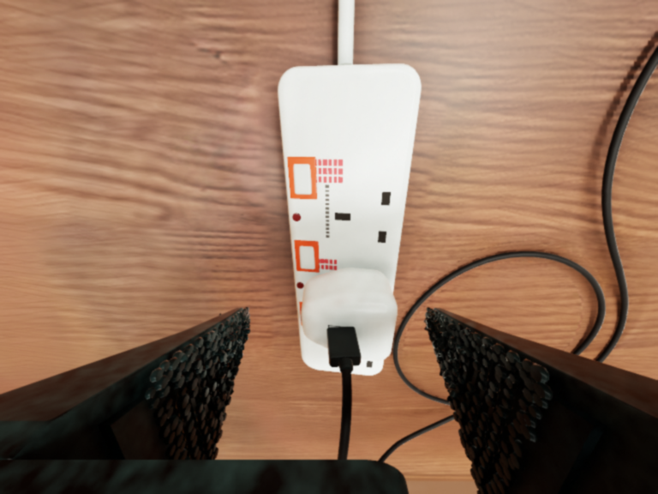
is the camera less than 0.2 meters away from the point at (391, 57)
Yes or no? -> Yes.
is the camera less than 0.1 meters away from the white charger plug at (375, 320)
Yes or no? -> No.
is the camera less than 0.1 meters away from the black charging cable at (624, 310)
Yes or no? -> No.
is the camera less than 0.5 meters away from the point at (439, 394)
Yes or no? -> Yes.
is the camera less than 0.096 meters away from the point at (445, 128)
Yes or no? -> No.
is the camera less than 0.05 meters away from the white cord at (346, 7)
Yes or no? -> No.
